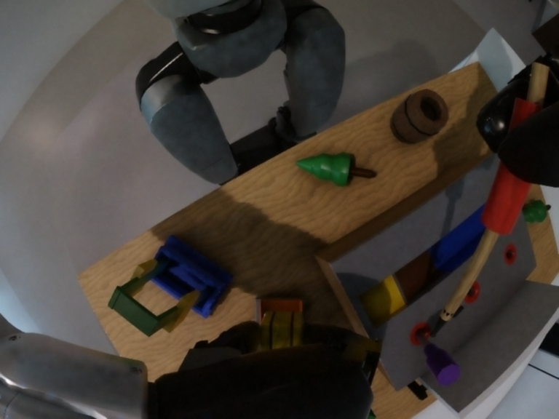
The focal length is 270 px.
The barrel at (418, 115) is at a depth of 197 mm.
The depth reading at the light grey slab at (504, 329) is 153 mm.
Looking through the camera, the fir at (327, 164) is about 220 mm away.
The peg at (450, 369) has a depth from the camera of 110 mm.
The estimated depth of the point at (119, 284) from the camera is 227 mm.
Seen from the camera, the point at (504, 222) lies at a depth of 75 mm.
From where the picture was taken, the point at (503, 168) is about 72 mm away.
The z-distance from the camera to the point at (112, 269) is 228 mm.
